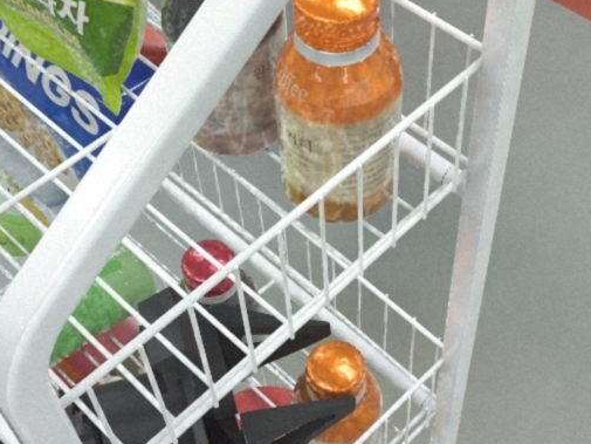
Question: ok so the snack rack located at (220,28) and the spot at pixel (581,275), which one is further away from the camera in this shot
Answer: The spot at pixel (581,275).

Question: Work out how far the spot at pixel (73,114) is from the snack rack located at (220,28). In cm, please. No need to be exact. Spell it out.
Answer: Forty-three centimetres.

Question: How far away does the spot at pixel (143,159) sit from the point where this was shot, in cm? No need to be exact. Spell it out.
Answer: Twenty-seven centimetres.

